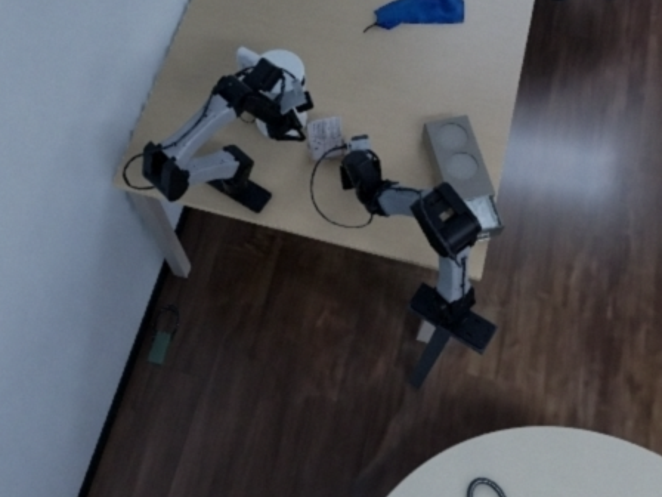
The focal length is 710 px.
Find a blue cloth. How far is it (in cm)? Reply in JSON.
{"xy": [436, 6], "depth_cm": 213.5}
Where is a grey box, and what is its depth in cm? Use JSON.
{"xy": [460, 159], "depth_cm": 185.5}
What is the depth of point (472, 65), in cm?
205.1
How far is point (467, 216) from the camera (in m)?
1.419
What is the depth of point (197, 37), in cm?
215.8
